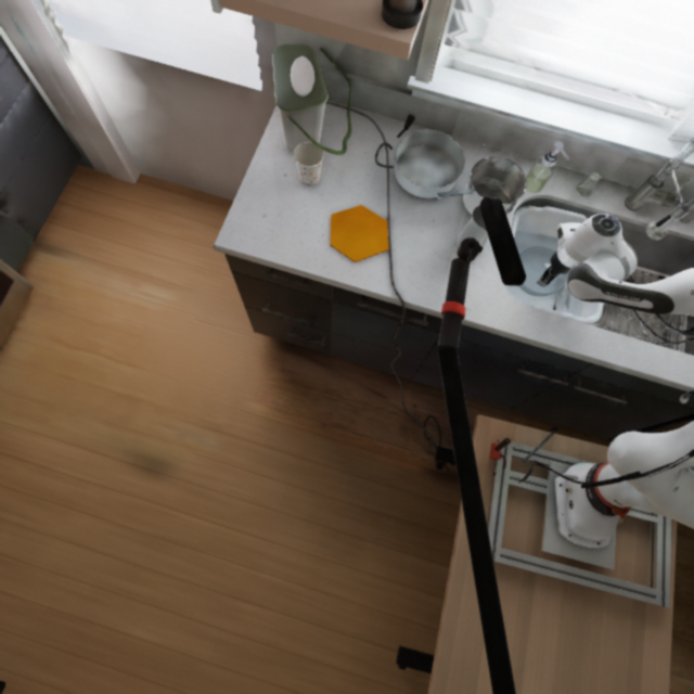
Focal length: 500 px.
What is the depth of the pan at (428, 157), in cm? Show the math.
Actual size ≈ 22.2 cm
Opposite edges: (394, 163), (465, 163)
Size in pixels = 465 - 394 = 71 px
Depth = focal length * actual size / size in pixels = 500 * 22.2 / 71 = 156.3 cm
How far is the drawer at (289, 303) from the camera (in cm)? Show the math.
Actual size ≈ 36.1 cm
Opposite edges: (237, 289), (331, 315)
Size in pixels = sqrt((331 - 237)^2 + (315 - 289)^2) = 98 px
Depth = focal length * actual size / size in pixels = 500 * 36.1 / 98 = 184.2 cm
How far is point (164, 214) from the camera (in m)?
2.557
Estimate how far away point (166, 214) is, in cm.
255.8
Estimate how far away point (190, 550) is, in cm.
206.9
